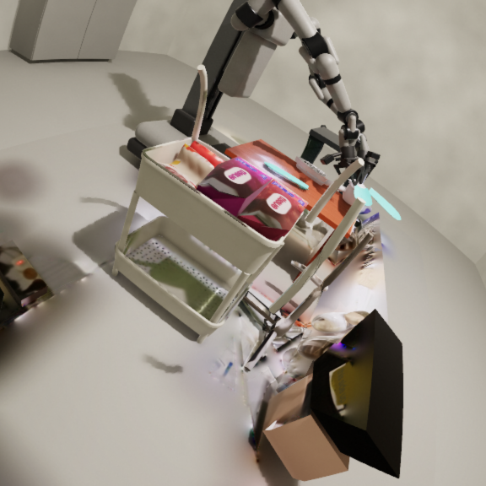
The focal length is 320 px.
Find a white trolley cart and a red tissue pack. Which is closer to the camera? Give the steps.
White trolley cart: at (185, 276), depth ≈ 98.1 cm
Red tissue pack: at (275, 206), depth ≈ 69.3 cm
Compare the depths: 69.3 < 98.1
Closer: red tissue pack
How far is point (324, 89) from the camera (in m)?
1.306
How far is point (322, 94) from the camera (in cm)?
130.8
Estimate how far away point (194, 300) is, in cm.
92.5
